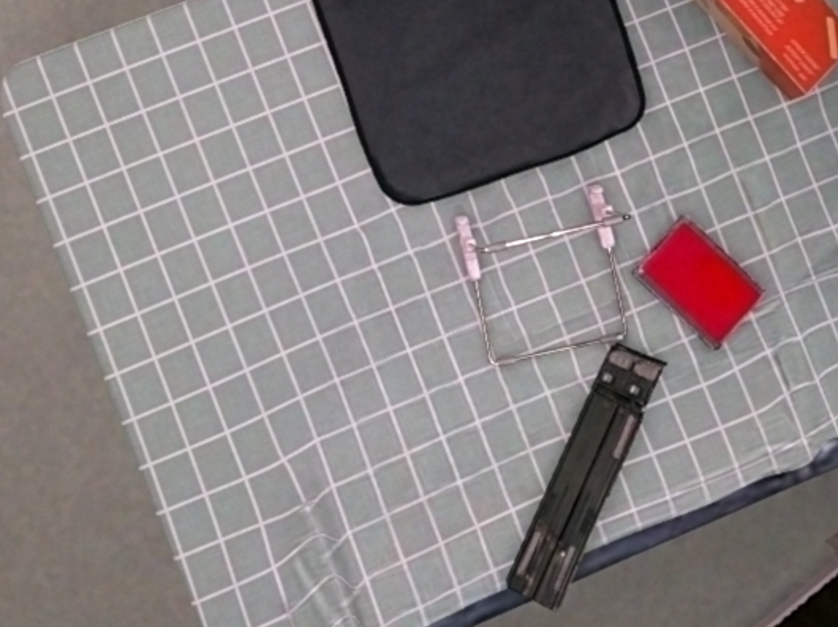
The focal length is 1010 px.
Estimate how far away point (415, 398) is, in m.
1.035
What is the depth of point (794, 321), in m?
1.068
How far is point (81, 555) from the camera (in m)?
1.700
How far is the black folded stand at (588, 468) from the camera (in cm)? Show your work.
Physical size ≈ 27.1 cm
Opposite edges: (530, 598), (640, 352)
Apparent size = √((640 - 530)² + (598 - 352)²) = 269 px
Distance from the camera = focal length · physical size / apparent size = 1010 · 27.1 / 269 = 101.8 cm
